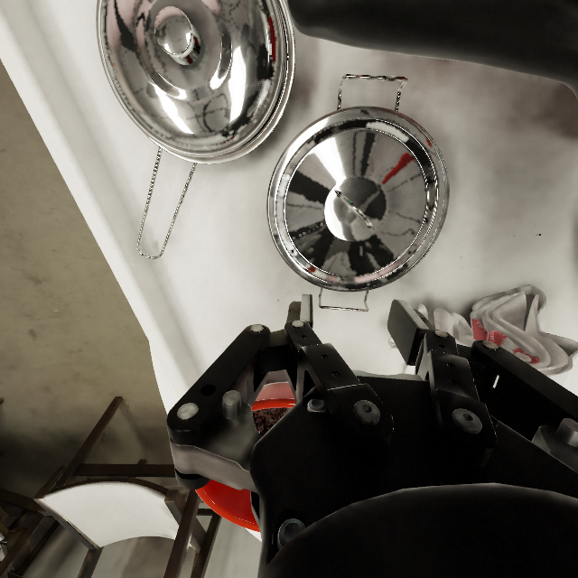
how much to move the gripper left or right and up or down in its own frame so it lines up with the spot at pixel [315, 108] left by 24 mm, up by 116 mm
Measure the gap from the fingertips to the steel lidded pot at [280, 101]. 124 mm
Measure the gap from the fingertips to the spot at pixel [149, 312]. 144 mm
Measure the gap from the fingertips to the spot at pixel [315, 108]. 125 mm
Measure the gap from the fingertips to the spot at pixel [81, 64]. 221 mm
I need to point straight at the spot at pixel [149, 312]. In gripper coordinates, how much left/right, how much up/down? left by 142 mm, down by 14 mm
